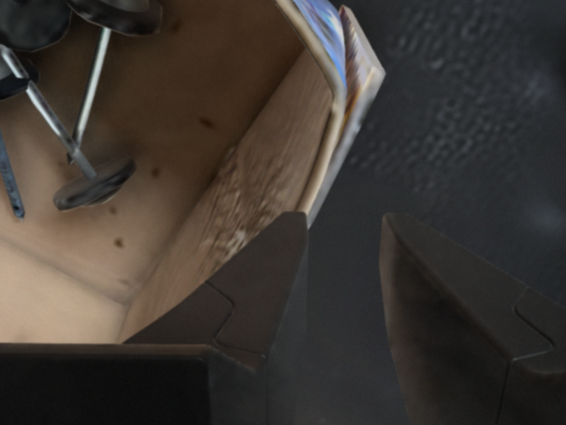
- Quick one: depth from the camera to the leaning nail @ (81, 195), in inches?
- Around 7.0 inches.
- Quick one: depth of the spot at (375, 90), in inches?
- Around 4.7 inches.
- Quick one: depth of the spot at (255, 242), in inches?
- Around 3.6 inches.
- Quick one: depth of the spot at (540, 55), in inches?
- Around 7.4 inches.
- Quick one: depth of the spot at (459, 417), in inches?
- Around 2.8 inches.
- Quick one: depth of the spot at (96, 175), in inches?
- Around 7.4 inches.
